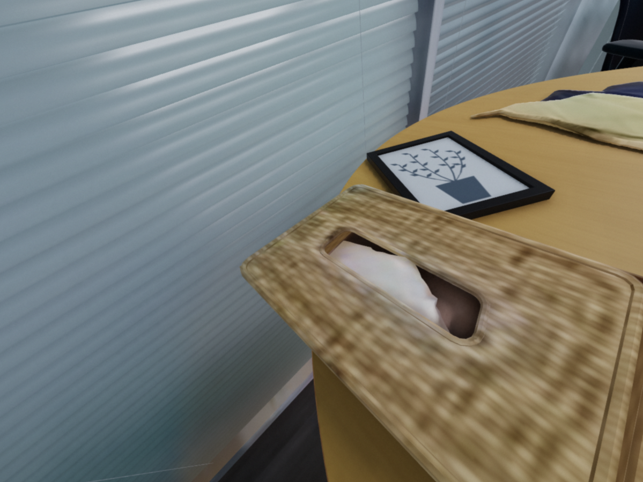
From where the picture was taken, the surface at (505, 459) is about 6.6 cm away.
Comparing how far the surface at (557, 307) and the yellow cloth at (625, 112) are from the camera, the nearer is the surface at (557, 307).
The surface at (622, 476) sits 6.5 cm from the camera.
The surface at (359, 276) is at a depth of 12.4 cm.
